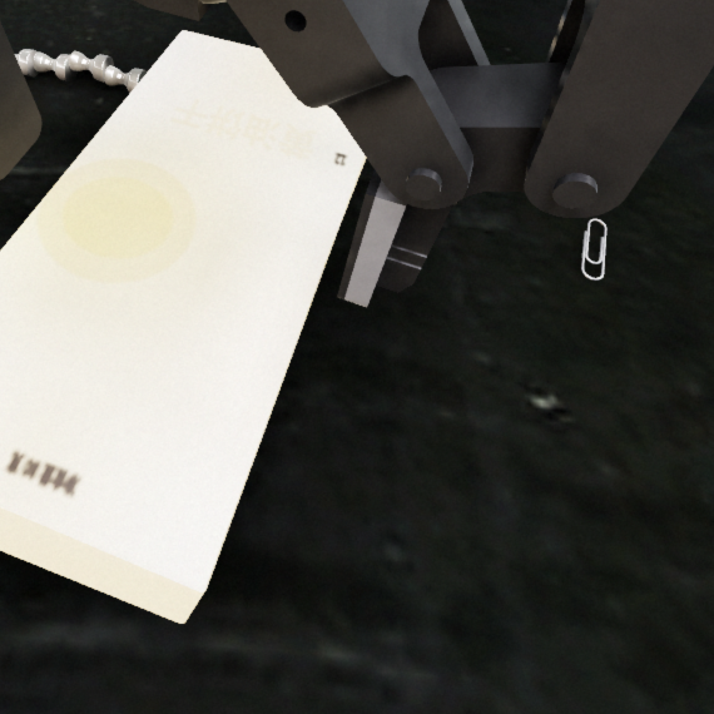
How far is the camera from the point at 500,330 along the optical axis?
0.19m

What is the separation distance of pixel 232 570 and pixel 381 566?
3.8 cm

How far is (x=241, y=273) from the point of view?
0.12m

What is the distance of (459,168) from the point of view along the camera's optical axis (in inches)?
2.89

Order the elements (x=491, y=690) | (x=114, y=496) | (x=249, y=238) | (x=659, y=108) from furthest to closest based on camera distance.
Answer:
1. (x=491, y=690)
2. (x=249, y=238)
3. (x=114, y=496)
4. (x=659, y=108)

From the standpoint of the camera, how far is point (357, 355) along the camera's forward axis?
174 mm

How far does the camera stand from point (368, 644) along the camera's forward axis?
0.15 metres

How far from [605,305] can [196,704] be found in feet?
0.55

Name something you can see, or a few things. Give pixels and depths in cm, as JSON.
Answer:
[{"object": "knobbly rod", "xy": [107, 74], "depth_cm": 19.5}, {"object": "pale yellow box", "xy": [128, 276], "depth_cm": 11.6}]

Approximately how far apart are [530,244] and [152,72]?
14.2cm

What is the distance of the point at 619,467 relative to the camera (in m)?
0.17

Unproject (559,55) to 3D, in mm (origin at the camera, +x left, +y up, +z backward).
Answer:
(-28, 43, -75)

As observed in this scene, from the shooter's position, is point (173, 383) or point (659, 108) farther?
point (173, 383)

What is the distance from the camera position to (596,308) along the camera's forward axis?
197 mm

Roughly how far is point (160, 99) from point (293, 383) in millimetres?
93

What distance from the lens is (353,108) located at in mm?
68

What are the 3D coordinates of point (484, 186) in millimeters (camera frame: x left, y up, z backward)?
(-18, 26, -82)

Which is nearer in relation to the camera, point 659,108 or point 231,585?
point 659,108
